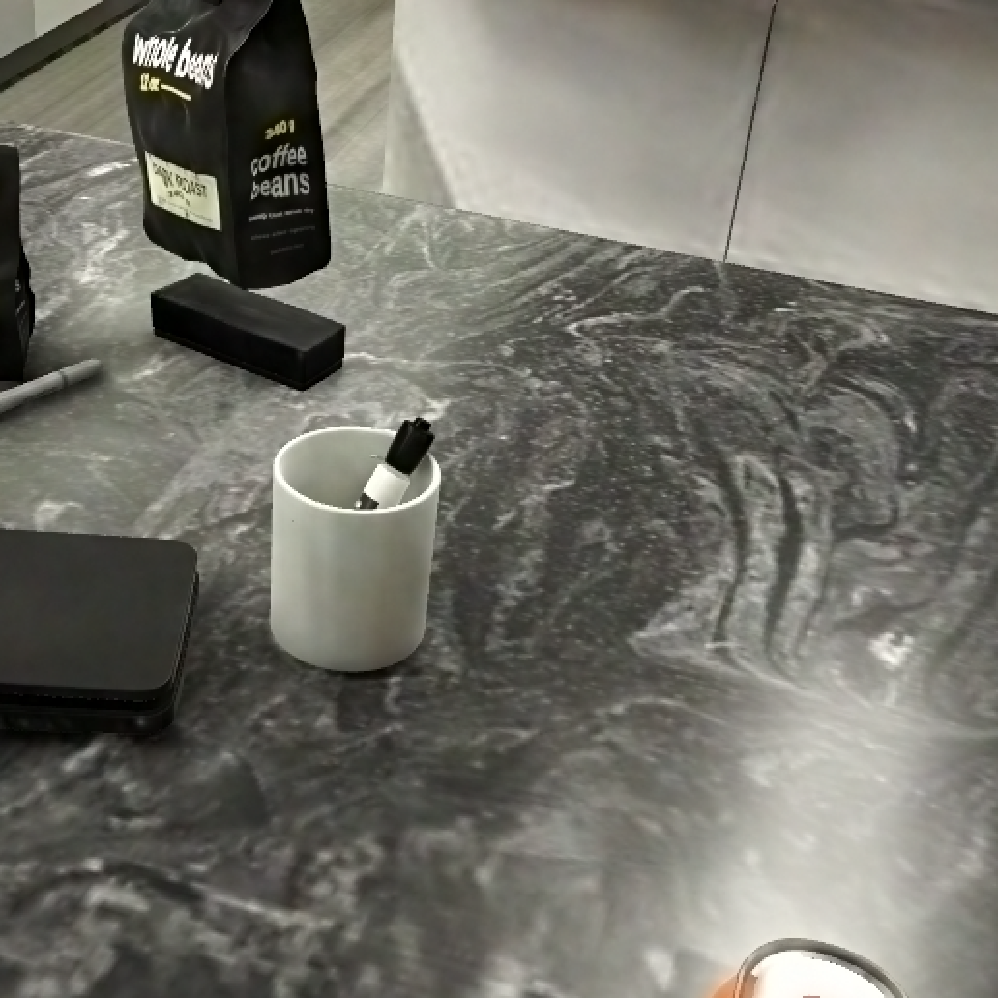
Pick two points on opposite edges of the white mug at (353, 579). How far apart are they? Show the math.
Real size ≈ 12.3 cm
Opposite edges: (352, 671), (357, 427)
Size in the image = √((357 − 352)² + (671 − 427)²) = 244 px
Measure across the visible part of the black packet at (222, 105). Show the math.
Real size ≈ 16.2 cm
Opposite edges: (213, 6), (239, 287)
Size in the image = √((239 − 213)² + (287 − 6)²) = 282 px
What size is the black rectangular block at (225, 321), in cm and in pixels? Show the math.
Real size ≈ 13.5 cm
Opposite edges: (151, 293), (342, 365)
Size in the image = √((342 − 151)² + (365 − 293)²) = 204 px
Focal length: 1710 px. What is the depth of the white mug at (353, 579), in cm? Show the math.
Depth = focal length × real size ÷ size in the image = 1710 × 12.3 ÷ 244 = 86.2 cm
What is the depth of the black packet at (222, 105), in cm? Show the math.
Depth = focal length × real size ÷ size in the image = 1710 × 16.2 ÷ 282 = 98.2 cm
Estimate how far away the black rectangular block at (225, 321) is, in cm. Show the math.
Depth = focal length × real size ÷ size in the image = 1710 × 13.5 ÷ 204 = 113.2 cm
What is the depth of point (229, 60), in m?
0.970
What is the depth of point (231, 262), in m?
1.024
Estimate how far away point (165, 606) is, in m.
0.840
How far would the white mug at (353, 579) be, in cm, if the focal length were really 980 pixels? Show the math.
Depth = focal length × real size ÷ size in the image = 980 × 12.3 ÷ 244 = 49.4 cm
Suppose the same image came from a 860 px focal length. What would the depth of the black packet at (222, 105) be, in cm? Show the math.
Depth = focal length × real size ÷ size in the image = 860 × 16.2 ÷ 282 = 49.4 cm
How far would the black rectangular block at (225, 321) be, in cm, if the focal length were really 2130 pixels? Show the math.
Depth = focal length × real size ÷ size in the image = 2130 × 13.5 ÷ 204 = 141.0 cm
